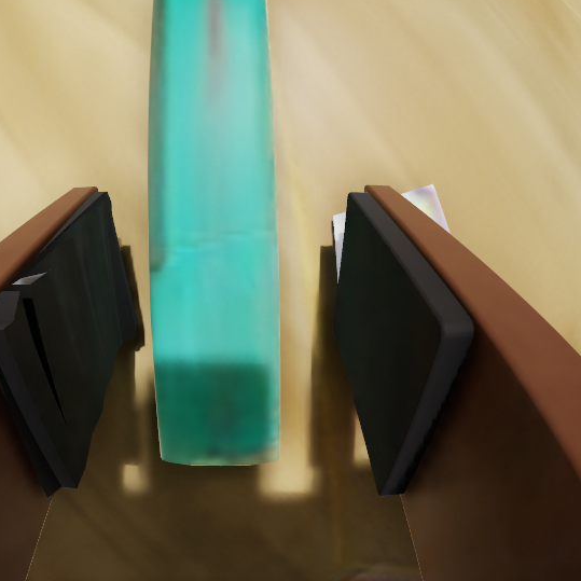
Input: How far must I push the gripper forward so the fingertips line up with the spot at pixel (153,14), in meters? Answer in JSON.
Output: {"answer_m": 0.02}
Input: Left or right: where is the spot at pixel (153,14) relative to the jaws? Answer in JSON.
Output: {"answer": "left"}
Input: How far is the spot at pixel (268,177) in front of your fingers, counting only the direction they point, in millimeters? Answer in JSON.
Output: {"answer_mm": 7}
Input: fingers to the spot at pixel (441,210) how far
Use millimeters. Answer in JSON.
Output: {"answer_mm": 45}
